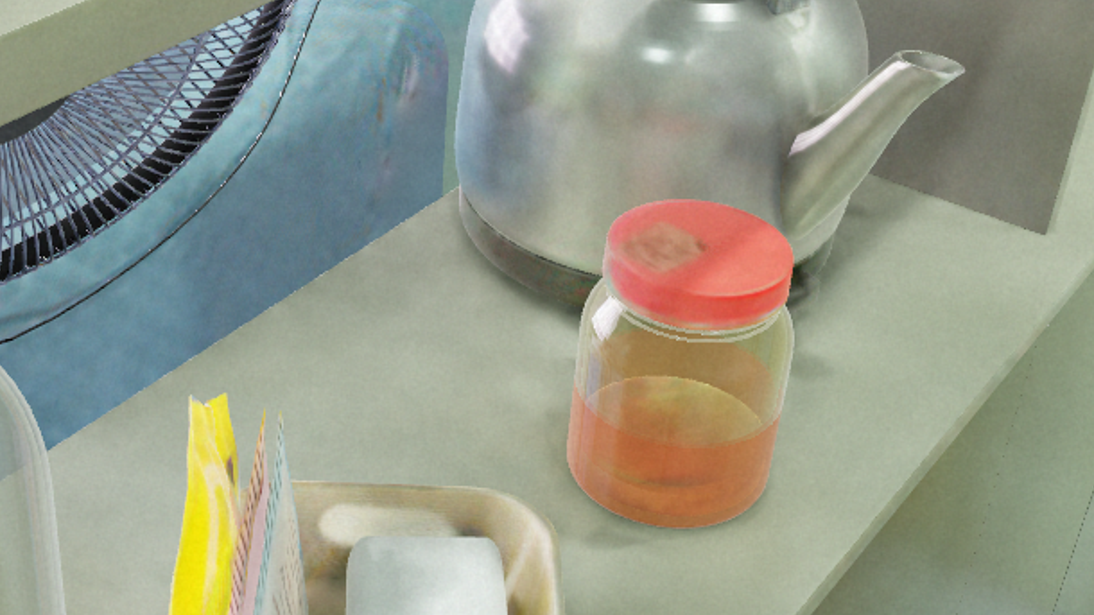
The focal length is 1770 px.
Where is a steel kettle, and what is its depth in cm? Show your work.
Location: (605, 119)
Edges: (459, 101), (923, 101)
Apparent size = 923 - 459 = 464 px
Actual size ≈ 25.7 cm
Distance = focal length * actual size / apparent size = 1770 * 25.7 / 464 = 98.0 cm
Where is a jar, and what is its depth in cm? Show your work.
Location: (646, 450)
Edges: (572, 393), (778, 424)
Apparent size = sqrt((778 - 572)^2 + (424 - 393)^2) = 208 px
Actual size ≈ 9.7 cm
Distance = focal length * actual size / apparent size = 1770 * 9.7 / 208 = 82.5 cm
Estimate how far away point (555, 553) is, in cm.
71.4
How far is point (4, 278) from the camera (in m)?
1.13
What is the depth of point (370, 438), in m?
0.88
